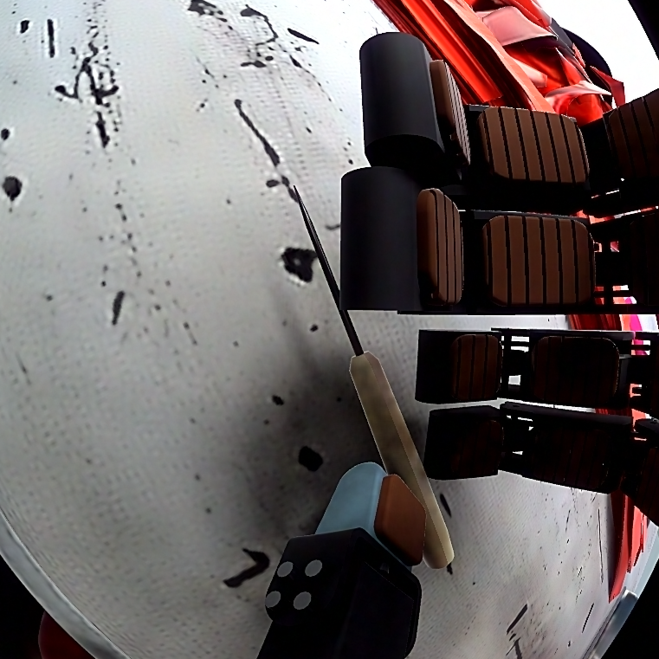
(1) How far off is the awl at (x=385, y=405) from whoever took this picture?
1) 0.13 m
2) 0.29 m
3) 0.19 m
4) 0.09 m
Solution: 4
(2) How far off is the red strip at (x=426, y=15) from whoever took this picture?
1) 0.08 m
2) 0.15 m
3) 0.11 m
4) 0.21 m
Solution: 2
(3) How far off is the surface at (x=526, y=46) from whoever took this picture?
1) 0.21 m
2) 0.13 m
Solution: 1
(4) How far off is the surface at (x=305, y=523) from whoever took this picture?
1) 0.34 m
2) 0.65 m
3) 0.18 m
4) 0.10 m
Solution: 4
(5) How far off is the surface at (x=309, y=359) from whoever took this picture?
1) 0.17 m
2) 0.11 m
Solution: 2
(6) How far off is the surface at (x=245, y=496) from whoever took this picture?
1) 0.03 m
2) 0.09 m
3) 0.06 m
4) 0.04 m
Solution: 2
